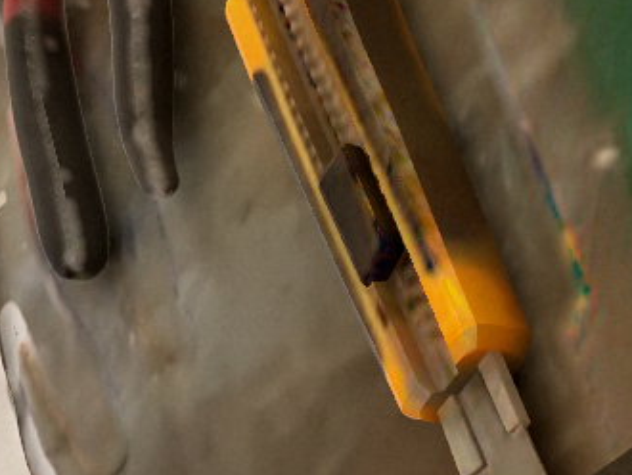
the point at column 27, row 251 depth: 0.876 m
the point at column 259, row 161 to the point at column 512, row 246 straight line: 0.096 m
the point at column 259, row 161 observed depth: 0.804 m
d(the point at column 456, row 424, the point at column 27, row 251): 0.196 m
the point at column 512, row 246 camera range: 0.728 m
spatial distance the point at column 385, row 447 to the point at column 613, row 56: 0.104 m
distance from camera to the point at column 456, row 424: 0.715 m
